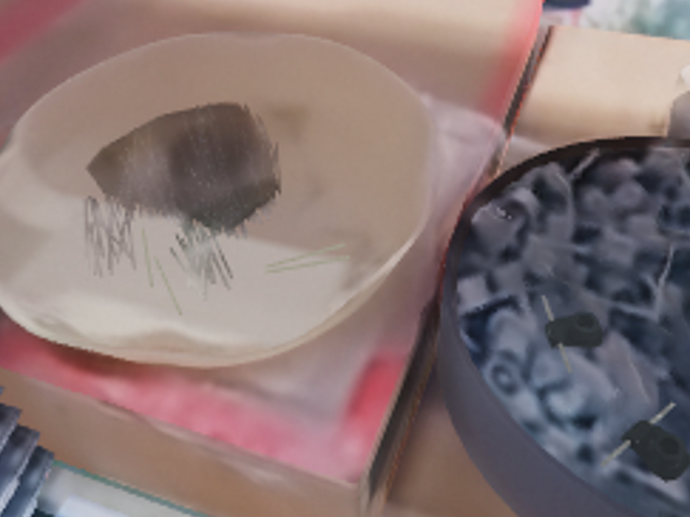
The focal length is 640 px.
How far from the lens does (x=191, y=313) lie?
10.61 inches

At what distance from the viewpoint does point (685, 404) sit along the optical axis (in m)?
0.234

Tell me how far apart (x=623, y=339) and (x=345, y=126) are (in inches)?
7.00

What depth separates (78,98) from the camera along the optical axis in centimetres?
33.4

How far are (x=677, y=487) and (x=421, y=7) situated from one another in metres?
0.351

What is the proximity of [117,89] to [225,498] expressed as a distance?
0.710 feet

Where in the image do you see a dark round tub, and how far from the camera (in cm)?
(501,444), 22.7 cm

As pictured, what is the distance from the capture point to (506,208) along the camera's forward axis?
29.1 cm

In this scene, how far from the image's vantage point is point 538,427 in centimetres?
23.4

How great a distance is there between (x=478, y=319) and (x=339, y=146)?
0.132 meters

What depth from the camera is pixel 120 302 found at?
10.87 inches

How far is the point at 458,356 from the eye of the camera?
242mm

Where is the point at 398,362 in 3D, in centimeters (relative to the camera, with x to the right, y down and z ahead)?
(2.1, 4.2, 24.9)

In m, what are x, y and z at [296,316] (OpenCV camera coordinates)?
(-0.020, 0.025, 0.265)

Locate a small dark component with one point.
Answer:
[665, 447]

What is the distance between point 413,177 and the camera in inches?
11.77
